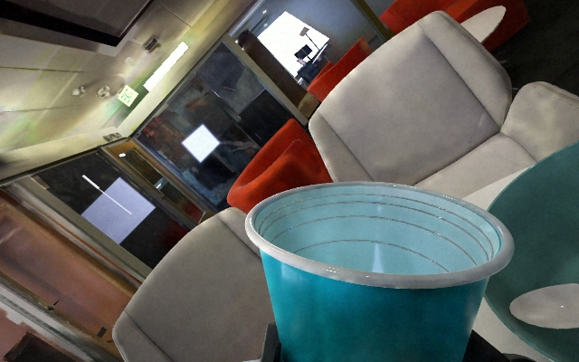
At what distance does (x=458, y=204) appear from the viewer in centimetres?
13.4

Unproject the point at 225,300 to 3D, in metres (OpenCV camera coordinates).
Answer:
(-0.198, 0.372, 0.970)

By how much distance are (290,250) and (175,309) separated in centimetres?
95.1

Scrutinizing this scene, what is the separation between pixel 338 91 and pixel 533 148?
580mm

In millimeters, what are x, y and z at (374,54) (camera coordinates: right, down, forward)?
(274, -404, 1000)

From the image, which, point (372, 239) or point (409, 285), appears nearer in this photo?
point (409, 285)

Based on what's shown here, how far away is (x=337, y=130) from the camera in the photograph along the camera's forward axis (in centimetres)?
108.1

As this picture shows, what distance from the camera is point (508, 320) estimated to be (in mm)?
175

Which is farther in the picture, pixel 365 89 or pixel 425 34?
pixel 365 89

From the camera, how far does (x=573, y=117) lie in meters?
0.552

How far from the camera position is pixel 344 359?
96mm

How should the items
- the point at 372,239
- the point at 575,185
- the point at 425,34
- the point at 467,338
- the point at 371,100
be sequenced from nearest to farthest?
the point at 467,338 → the point at 372,239 → the point at 575,185 → the point at 425,34 → the point at 371,100

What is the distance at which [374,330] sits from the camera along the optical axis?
3.47 inches

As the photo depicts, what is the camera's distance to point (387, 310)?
0.278 feet

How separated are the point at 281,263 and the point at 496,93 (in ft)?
3.158

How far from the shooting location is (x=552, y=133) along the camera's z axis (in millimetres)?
628

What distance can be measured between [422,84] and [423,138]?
0.538ft
